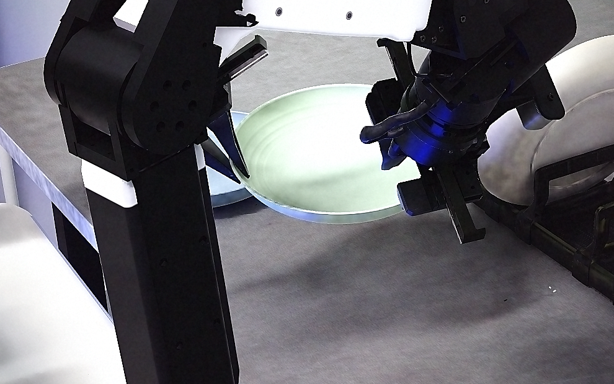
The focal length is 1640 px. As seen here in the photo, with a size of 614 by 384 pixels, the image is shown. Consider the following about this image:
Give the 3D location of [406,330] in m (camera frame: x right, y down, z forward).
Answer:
(0.084, 0.117, 1.384)

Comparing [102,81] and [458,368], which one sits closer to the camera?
[102,81]

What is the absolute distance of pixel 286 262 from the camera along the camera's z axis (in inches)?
58.92

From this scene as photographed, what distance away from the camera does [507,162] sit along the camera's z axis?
56.73 inches

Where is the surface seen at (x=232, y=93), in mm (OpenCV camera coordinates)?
(-83, -111, 1838)

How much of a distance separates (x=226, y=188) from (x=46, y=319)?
27.1 centimetres

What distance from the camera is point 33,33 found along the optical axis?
2.681 meters

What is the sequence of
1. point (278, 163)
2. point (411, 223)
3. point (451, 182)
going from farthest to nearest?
point (411, 223) > point (278, 163) > point (451, 182)

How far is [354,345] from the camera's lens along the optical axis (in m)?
1.368

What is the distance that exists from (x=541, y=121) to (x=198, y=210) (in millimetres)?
333

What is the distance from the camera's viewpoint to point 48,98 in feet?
6.092

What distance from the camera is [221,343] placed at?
100.9 centimetres

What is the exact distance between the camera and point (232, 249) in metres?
1.524

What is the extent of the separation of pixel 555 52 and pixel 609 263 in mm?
352

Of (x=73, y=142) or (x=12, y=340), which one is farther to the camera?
(x=12, y=340)

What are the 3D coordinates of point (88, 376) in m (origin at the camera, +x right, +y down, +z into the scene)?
(-0.179, 0.151, 1.346)

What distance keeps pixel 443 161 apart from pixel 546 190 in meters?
0.317

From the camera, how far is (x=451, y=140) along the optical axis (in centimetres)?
114.9

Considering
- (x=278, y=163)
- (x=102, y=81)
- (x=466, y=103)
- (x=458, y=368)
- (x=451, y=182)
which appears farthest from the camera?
(x=278, y=163)

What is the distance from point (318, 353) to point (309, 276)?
0.126 metres

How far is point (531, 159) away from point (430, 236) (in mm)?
133

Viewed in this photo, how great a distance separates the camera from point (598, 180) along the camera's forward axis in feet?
5.020

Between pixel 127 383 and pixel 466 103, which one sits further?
pixel 466 103
